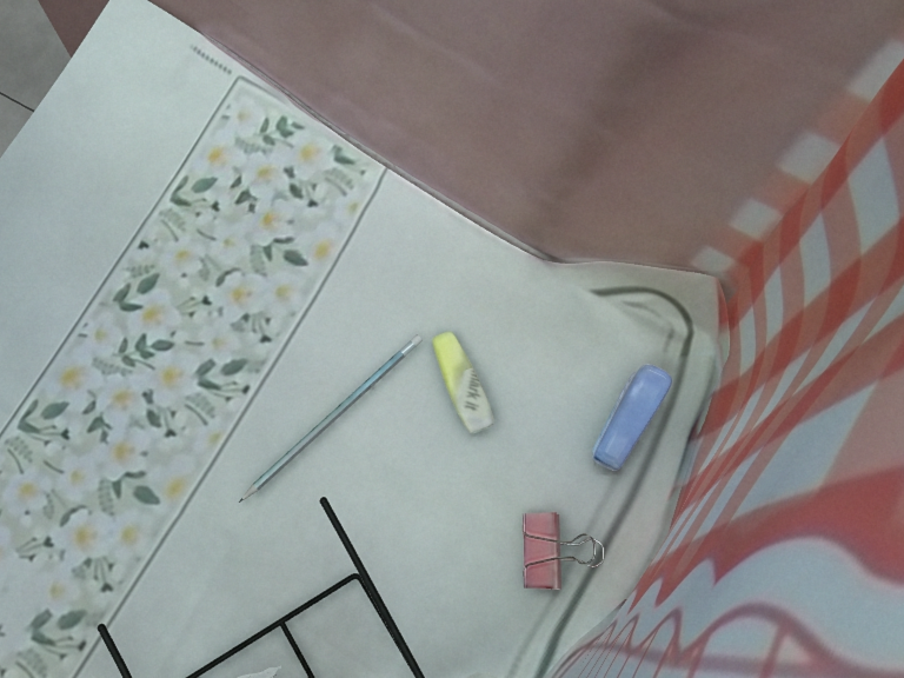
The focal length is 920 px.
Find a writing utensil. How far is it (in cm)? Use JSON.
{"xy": [333, 417], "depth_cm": 71.7}
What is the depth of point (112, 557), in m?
0.702
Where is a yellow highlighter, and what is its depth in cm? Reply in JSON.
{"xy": [471, 386], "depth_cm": 71.2}
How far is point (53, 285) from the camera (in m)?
0.768
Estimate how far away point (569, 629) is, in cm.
66.6
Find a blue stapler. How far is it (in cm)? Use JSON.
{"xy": [637, 407], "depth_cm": 66.3}
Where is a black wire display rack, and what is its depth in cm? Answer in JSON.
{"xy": [376, 599], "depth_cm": 42.4}
